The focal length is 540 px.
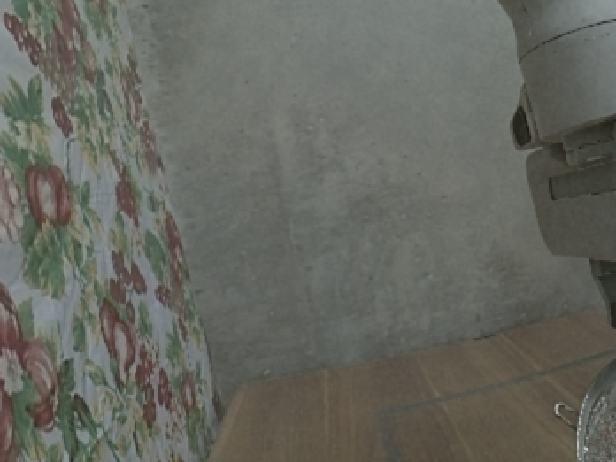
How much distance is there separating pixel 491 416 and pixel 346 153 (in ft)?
1.715

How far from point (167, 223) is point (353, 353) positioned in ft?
1.382

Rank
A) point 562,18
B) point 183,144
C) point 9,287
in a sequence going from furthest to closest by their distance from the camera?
point 183,144, point 9,287, point 562,18

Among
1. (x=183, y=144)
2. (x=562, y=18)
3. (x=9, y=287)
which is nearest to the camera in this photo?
(x=562, y=18)

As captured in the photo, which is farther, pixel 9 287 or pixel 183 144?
pixel 183 144

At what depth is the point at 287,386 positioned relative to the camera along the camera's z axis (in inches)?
36.98

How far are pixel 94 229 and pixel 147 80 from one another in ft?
1.714

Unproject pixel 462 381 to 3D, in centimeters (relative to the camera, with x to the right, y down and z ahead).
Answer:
(25.0, 23.6, 80.8)

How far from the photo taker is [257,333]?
0.996 meters

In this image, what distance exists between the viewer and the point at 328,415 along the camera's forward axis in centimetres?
78.9

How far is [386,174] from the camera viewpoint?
969 millimetres

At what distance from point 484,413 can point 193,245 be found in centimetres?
59.3

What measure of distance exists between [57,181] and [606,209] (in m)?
0.439

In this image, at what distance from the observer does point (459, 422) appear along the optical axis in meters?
0.679

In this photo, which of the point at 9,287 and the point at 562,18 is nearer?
the point at 562,18

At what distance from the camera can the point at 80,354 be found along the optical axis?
43.1 centimetres

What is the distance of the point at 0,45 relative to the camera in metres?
0.372

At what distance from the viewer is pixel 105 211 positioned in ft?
1.894

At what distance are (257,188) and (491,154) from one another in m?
0.443

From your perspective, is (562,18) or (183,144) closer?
(562,18)

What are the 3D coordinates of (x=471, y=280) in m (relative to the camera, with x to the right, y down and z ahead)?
(0.311, 0.092, 0.981)

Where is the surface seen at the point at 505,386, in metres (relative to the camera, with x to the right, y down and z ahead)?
(0.302, 0.231, 0.751)

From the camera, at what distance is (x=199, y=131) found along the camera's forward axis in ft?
3.179
